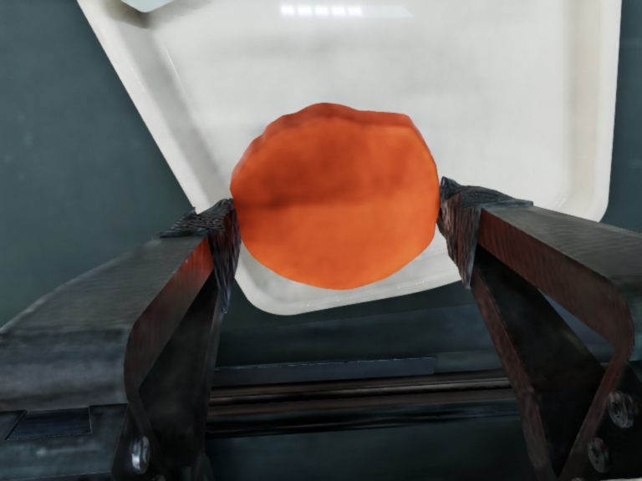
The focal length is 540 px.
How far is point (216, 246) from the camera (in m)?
0.122
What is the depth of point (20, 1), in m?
0.163
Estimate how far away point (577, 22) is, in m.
0.173
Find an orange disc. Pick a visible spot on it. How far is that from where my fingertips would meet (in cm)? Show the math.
Where the fingertips would meet: pixel (335, 200), depth ≈ 14.9 cm
Orange disc: pixel (352, 220), depth ≈ 14.5 cm
Ahead = object depth - fingertip depth = 14.5 - 14.9 = -0.4 cm
Right of the fingertips ≈ 0.4 cm
Down from the fingertips ≈ 0.6 cm
Straight-line distance = √(ahead² + right² + down²) = √((-0.4)² + 0.4² + 0.6²) = 0.8 cm
